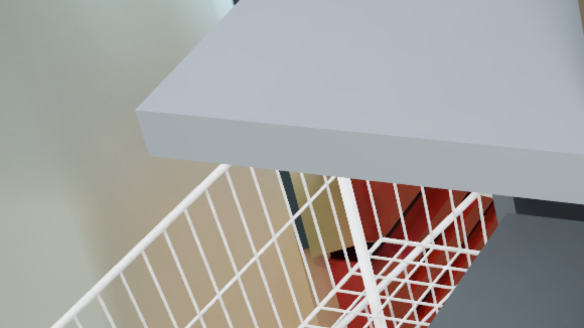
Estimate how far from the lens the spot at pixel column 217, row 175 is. Estimated at 1.64 meters.
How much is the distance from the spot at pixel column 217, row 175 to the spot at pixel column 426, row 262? Around 0.25 meters.
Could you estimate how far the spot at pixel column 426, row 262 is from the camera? The spot at pixel column 426, row 262 sits about 1.81 meters away.
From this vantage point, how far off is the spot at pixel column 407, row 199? Roughly 2.04 meters.
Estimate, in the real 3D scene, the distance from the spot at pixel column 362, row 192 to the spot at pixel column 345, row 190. 0.28 meters
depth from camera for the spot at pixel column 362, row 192 About 1.97 meters from the camera.
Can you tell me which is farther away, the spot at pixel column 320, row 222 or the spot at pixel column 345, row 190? The spot at pixel column 320, row 222 is more distant.
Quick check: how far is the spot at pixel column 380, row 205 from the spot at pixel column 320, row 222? About 0.06 meters apart.
